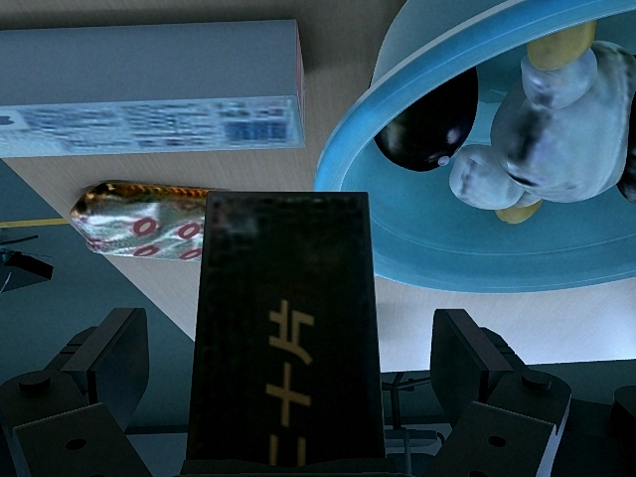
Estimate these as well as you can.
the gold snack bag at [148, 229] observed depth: 419 millimeters
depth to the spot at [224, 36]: 273 millimeters
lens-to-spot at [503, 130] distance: 254 millimeters
